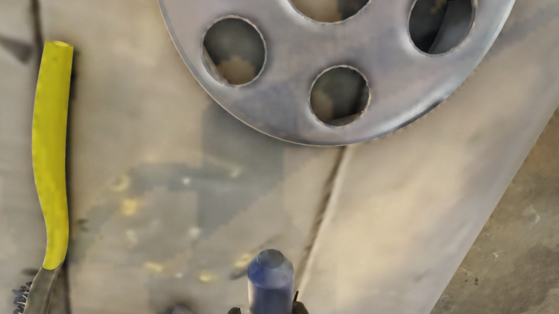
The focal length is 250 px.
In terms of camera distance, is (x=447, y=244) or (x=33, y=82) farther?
(x=447, y=244)

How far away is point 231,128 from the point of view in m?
0.110

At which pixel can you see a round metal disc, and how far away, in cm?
(385, 34), 7.0 cm

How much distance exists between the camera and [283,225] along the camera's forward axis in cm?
13.0

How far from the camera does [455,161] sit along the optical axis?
11.8 centimetres

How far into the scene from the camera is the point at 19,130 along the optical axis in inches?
4.28

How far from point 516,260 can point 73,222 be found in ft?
4.532

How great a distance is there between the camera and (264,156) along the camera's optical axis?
116mm

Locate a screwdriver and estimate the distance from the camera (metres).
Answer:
(272,266), 0.070 metres

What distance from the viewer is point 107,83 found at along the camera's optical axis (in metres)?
0.102

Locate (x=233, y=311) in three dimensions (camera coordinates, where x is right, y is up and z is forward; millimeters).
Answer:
(-15, -52, 85)

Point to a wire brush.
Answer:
(55, 61)

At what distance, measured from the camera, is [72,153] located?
0.372 ft

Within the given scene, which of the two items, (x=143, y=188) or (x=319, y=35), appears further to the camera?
(x=143, y=188)

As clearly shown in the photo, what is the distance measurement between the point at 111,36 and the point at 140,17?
0.046ft

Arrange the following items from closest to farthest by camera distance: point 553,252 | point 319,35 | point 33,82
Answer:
point 319,35, point 33,82, point 553,252

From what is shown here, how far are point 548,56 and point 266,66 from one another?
11.6 cm

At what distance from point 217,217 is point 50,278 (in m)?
0.092

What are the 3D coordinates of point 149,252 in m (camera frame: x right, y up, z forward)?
(-0.070, -0.052, 0.135)

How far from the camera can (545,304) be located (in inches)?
43.00
